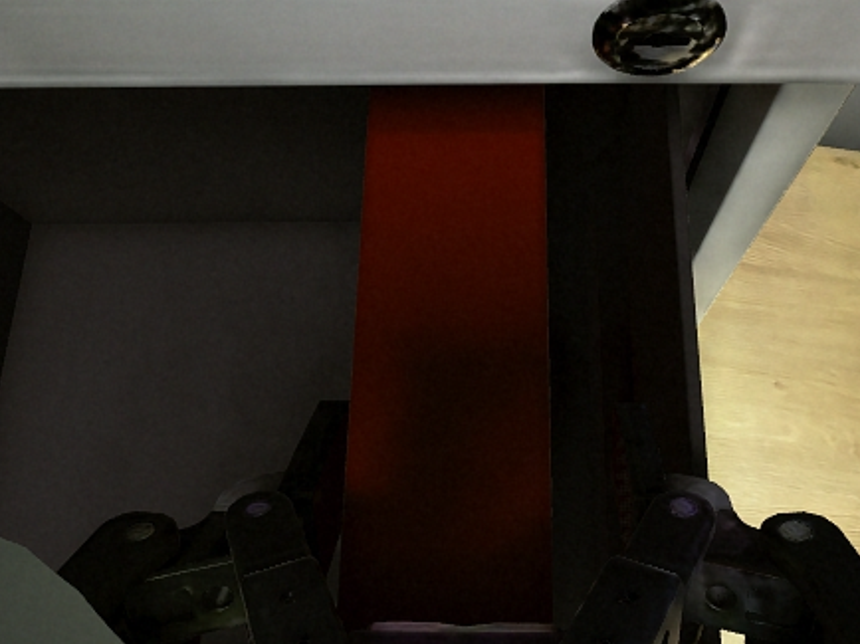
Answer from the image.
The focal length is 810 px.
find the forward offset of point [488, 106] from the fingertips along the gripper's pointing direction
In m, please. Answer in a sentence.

For the fingertips to be even with point [488, 106], the arm must advance 0.016 m.

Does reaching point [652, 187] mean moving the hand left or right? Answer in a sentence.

From the hand's current position, point [652, 187] is to the right.

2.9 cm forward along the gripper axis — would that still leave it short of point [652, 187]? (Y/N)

Y

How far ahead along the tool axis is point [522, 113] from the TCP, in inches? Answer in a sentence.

The axial distance from the jaws to point [522, 113] is 0.6 in.

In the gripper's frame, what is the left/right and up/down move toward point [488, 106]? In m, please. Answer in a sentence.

The alignment correction needed for point [488, 106] in the end effector's frame is 0.001 m right and 0.073 m up.

